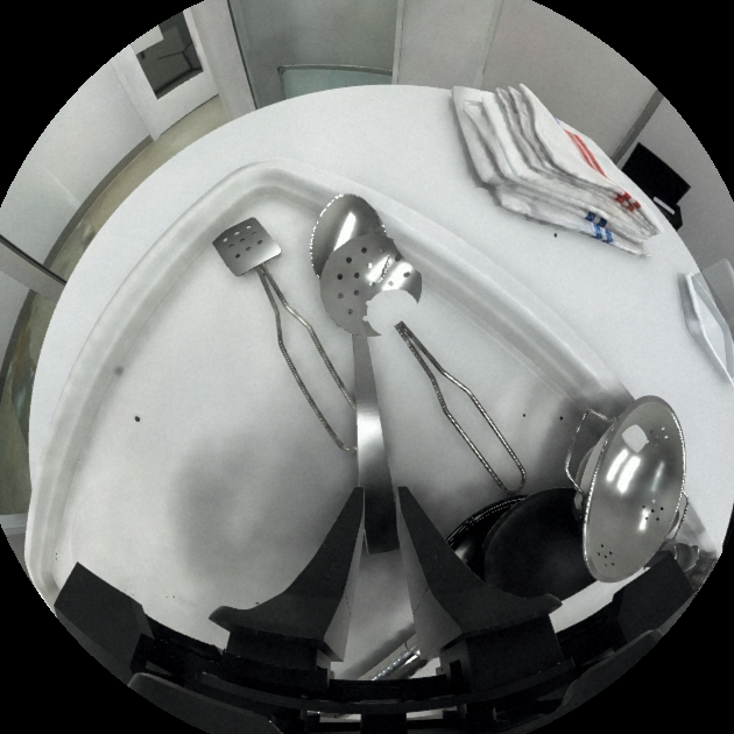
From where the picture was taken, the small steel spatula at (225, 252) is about 13.8 centimeters away.
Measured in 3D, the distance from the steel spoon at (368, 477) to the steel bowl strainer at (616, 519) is 15.5 centimeters.
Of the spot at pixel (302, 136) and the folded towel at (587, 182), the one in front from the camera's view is the folded towel at (587, 182).
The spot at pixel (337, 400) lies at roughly 12.5 centimeters from the camera.
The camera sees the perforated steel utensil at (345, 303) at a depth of 12.9 centimeters.
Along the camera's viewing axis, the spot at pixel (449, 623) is 4.3 centimeters out.
